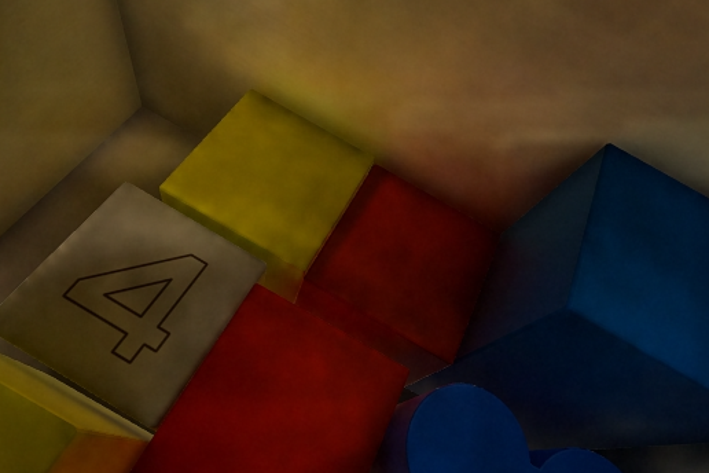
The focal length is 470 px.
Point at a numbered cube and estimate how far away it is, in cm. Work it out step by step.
Location: (136, 271)
Opposite edges: (75, 382), (179, 211)
Apparent span = √((179 − 75)² + (382 − 211)²) = 200 px
Actual span ≈ 2.9 cm
Depth = focal length × actual span ÷ apparent span = 470 × 2.9 ÷ 200 = 6.8 cm
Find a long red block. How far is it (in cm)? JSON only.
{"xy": [297, 410], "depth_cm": 6.9}
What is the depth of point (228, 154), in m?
0.087
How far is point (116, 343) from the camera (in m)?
0.069
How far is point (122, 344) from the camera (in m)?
0.069
